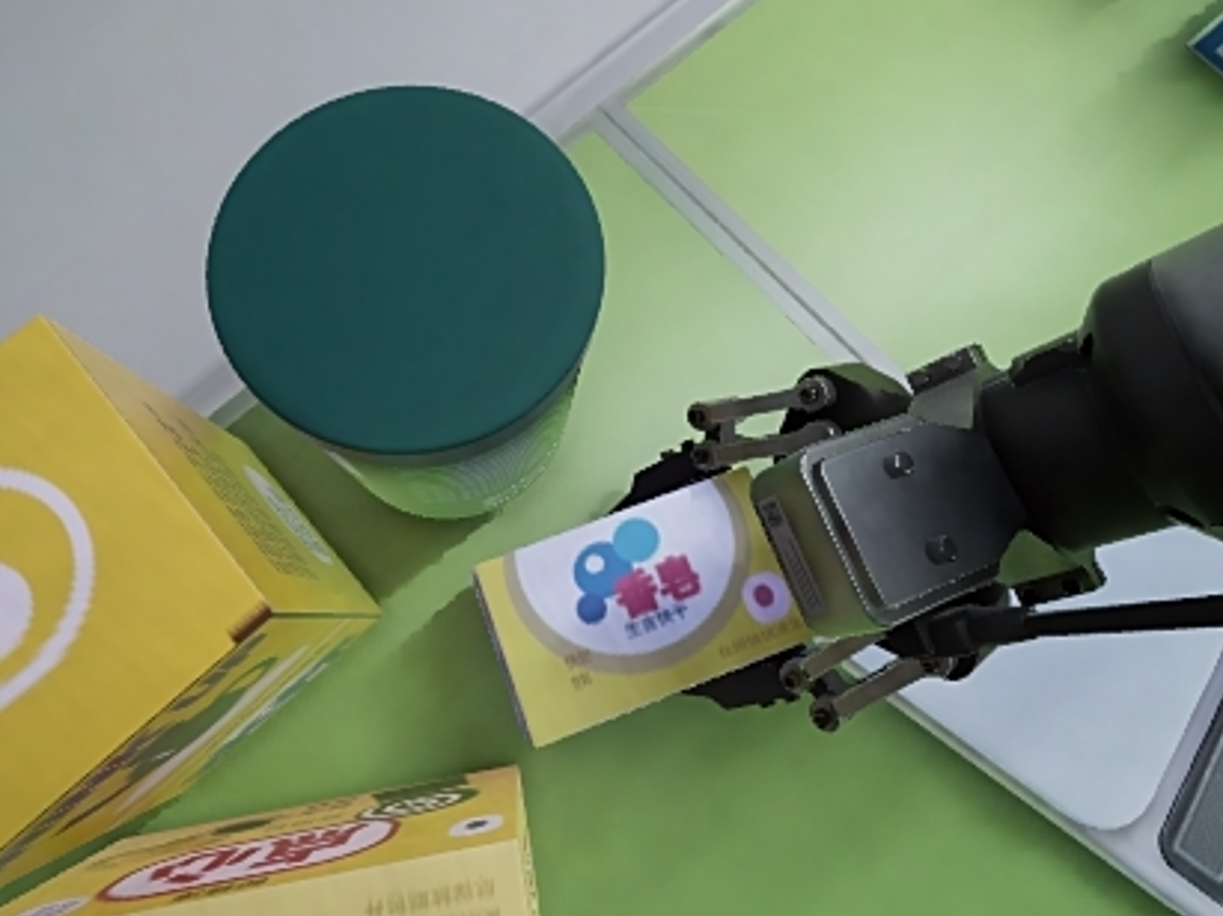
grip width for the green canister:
0.102 m
